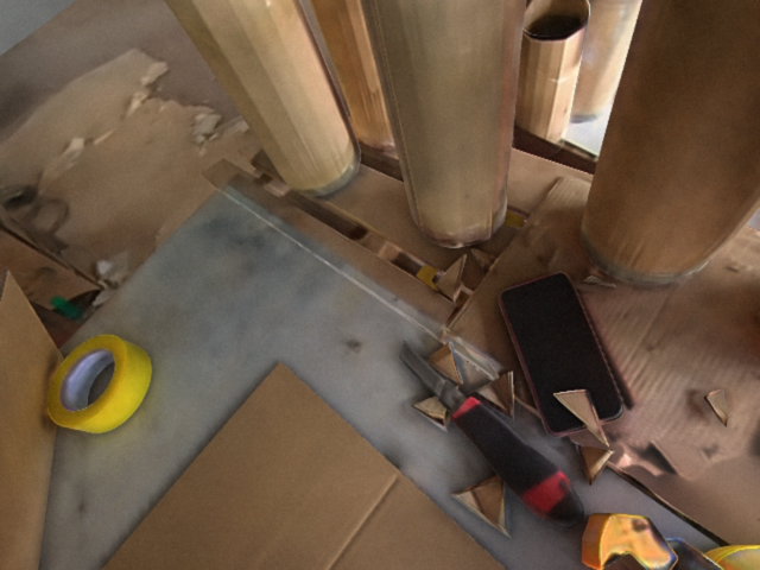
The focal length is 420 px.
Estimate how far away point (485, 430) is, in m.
0.406
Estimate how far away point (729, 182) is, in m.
0.304
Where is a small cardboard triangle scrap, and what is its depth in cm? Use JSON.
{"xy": [477, 495], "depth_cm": 39.0}
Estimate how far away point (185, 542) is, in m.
0.450
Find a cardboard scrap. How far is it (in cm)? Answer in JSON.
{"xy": [443, 416], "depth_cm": 43.0}
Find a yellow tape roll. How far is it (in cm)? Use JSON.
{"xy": [116, 349], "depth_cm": 56.4}
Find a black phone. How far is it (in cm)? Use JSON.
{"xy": [561, 353], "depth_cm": 42.2}
